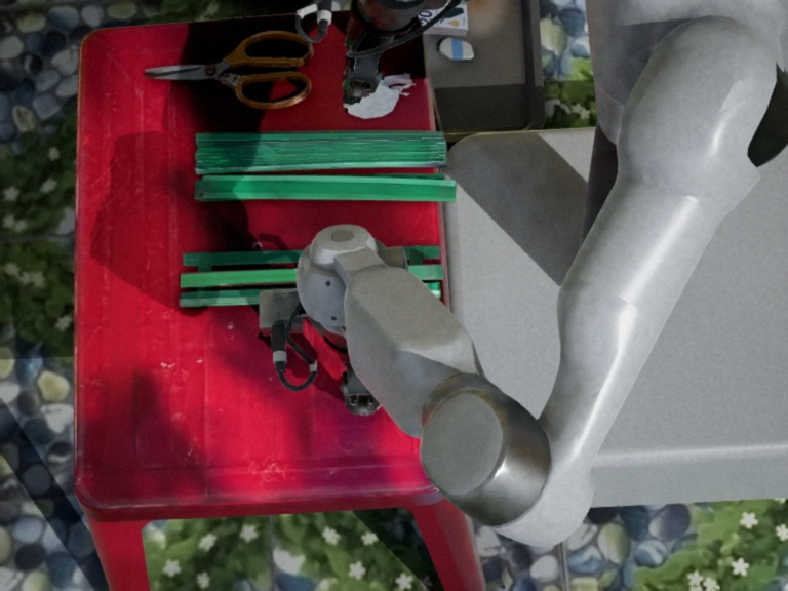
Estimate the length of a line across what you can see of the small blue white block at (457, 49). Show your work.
Physical size ≈ 5.0 cm
Endpoints: (439, 49), (471, 49)
Apparent size = 471 − 439 = 32 px
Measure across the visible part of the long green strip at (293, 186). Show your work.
Physical size ≈ 30.4 cm
Endpoints: (200, 185), (456, 189)
Apparent size = √((456 − 200)² + (189 − 185)²) = 256 px
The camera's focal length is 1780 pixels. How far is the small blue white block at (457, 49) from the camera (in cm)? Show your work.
Depth = focal length × physical size ÷ apparent size = 1780 × 5.0 ÷ 32 = 278.1 cm
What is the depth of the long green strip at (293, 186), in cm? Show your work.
Depth = focal length × physical size ÷ apparent size = 1780 × 30.4 ÷ 256 = 211.4 cm
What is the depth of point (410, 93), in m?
2.16
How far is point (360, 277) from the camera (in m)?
1.61
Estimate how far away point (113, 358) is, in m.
2.03
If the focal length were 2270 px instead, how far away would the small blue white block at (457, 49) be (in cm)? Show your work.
Depth = focal length × physical size ÷ apparent size = 2270 × 5.0 ÷ 32 = 354.7 cm
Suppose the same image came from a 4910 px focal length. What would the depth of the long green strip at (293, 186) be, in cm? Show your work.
Depth = focal length × physical size ÷ apparent size = 4910 × 30.4 ÷ 256 = 583.1 cm
